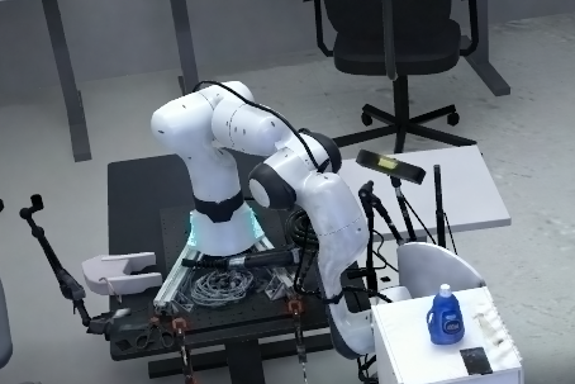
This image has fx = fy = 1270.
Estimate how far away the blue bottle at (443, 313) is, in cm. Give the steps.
Actual size: about 11.3 cm
Edges: (439, 292), (449, 344)
Size in pixels = sqrt((449 - 439)^2 + (344 - 292)^2) = 53 px
Distance from the camera = focal length * actual size / size in pixels = 1270 * 11.3 / 53 = 270.8 cm
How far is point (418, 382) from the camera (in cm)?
249.3
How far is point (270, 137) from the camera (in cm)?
268.2
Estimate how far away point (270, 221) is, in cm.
326.9
